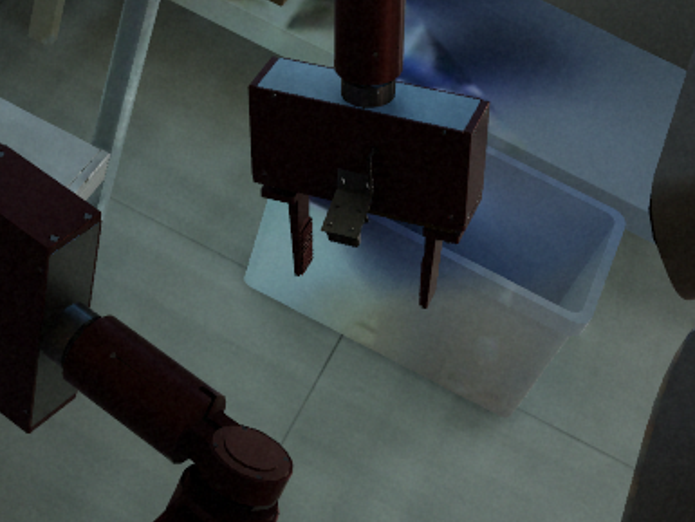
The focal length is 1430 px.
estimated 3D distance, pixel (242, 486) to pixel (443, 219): 29.3 cm
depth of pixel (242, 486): 77.4 cm
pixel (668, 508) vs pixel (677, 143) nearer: pixel (677, 143)
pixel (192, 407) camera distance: 79.0 cm
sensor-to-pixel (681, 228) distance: 40.5 cm
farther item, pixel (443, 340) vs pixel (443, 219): pixel (443, 340)
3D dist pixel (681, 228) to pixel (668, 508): 19.2 cm
